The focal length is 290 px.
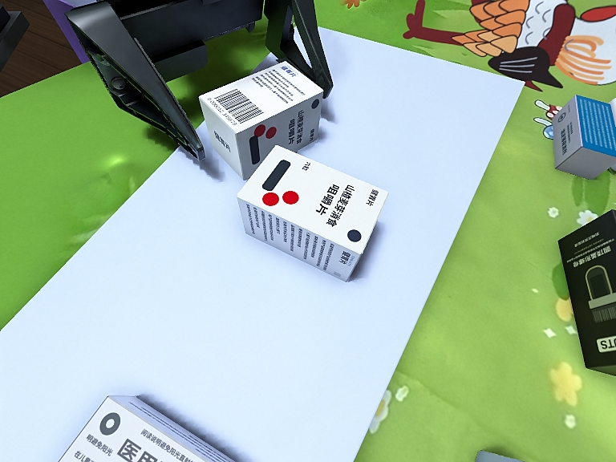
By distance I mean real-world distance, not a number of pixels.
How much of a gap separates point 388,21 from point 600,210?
0.278 meters

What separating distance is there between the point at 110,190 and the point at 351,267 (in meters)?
0.170

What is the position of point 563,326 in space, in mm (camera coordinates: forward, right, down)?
(172, 152, 56)

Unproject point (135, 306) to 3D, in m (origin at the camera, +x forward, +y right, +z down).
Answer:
(0.148, -0.088, 0.039)

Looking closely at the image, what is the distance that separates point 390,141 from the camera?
22.4cm

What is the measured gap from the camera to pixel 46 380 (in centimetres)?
13.0

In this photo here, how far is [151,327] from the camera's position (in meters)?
0.144

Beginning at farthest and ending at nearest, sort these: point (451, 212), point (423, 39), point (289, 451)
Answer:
point (423, 39) > point (451, 212) > point (289, 451)

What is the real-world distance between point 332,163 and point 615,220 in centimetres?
16.9

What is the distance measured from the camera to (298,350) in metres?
0.144

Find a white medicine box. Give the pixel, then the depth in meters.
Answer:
[293, 184], 0.147 meters

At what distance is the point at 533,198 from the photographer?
0.221 metres

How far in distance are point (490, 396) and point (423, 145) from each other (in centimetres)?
16.9

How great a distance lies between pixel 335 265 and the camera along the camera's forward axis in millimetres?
151

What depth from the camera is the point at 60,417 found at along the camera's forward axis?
0.405 ft

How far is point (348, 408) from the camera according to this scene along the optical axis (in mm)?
133

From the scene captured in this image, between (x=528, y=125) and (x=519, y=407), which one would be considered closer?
(x=519, y=407)

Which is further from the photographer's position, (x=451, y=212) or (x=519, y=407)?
(x=451, y=212)
